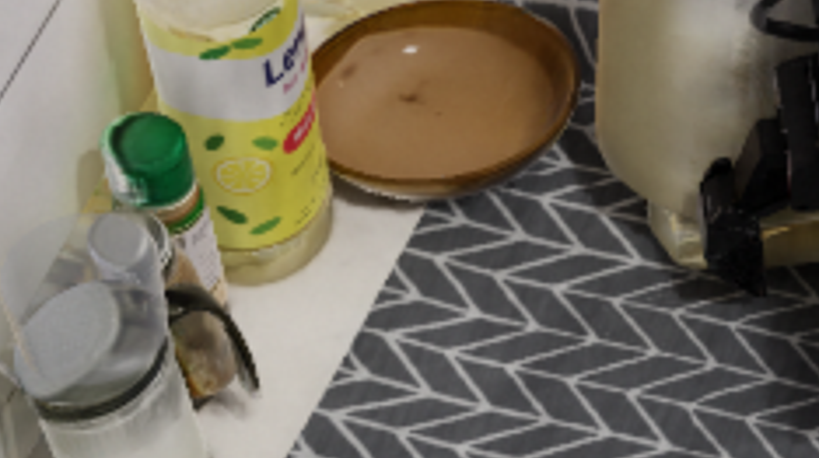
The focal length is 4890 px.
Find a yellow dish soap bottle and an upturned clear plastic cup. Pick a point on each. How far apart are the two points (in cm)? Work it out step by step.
Yellow dish soap bottle: at (246, 50), depth ≈ 220.1 cm
Upturned clear plastic cup: at (68, 295), depth ≈ 210.9 cm
Gap in the image plane ≈ 13.1 cm
Depth gap = 220.1 − 210.9 = 9.2 cm
Straight-line distance = √(gap in the image plane² + depth gap²) = √(13.1² + 9.2²) = 16.0 cm
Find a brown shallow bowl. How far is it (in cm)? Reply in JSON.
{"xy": [467, 85], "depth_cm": 238.3}
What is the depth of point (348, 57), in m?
2.380
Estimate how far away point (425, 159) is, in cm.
234.5
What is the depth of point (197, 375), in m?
2.222
